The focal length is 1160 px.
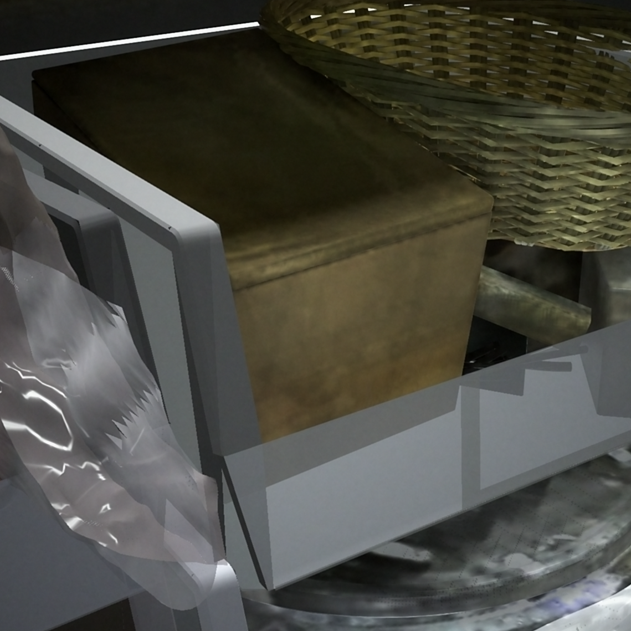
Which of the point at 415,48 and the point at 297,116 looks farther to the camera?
the point at 415,48

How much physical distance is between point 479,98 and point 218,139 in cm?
9.0

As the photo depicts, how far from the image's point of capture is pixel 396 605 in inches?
16.56

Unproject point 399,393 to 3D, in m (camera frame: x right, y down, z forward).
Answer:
(0.030, 0.028, 0.413)

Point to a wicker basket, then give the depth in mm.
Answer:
(548, 150), 397 mm

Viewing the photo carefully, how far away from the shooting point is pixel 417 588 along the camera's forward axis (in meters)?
0.422

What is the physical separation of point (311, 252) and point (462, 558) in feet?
0.515

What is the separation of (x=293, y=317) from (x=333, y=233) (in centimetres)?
2.9

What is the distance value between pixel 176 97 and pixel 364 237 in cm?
11.0

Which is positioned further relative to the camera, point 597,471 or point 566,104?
point 566,104

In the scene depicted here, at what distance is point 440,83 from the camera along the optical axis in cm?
40.0

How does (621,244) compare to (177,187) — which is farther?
(621,244)

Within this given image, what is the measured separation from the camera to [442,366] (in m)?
0.418

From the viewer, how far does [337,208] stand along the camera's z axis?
1.214 ft

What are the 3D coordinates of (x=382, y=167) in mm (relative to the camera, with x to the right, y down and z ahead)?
(23, -50, 394)

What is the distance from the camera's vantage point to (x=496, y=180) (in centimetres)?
41.4

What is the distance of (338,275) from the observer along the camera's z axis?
36.0 cm

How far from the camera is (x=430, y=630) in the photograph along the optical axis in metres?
0.430
